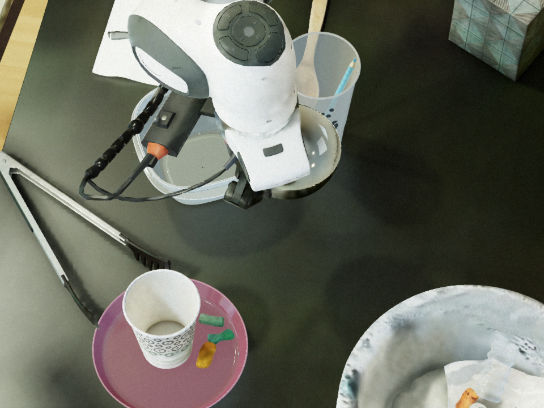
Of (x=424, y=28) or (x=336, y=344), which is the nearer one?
(x=336, y=344)

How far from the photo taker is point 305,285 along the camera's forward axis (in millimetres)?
2185

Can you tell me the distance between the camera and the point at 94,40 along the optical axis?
2.368 metres

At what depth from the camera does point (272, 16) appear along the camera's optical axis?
1714 mm

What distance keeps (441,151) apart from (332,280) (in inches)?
9.17

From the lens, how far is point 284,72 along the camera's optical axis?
1.726 metres

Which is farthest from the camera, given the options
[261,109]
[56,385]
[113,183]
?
[113,183]

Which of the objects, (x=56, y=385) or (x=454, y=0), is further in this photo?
(x=454, y=0)

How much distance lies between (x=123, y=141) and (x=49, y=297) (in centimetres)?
32.8

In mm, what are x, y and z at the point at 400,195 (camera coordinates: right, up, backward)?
(162, 10, -2247)

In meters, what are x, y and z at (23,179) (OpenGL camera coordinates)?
(-0.314, 0.031, -2.263)

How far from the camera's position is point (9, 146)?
228.7 centimetres

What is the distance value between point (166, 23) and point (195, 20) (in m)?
0.034

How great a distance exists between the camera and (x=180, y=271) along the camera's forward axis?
7.206ft

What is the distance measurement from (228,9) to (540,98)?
0.724 metres

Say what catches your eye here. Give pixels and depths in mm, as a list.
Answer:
- translucent whitish strip (501, 348): 1869 mm
- orange gummy sweet (209, 352): 2131 mm
- white patterned paper cup (168, 313): 2134 mm

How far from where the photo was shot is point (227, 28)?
170.2 centimetres

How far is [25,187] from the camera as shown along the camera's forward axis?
2257 millimetres
